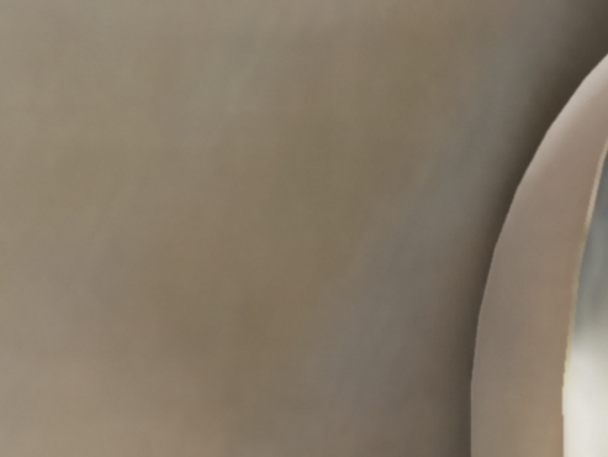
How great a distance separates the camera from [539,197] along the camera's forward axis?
16.2 centimetres

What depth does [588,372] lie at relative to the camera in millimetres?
117

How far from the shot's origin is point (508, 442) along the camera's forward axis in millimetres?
153

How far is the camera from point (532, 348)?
14.6 cm

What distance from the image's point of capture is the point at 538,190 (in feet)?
0.54

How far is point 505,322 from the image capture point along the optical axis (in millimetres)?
159
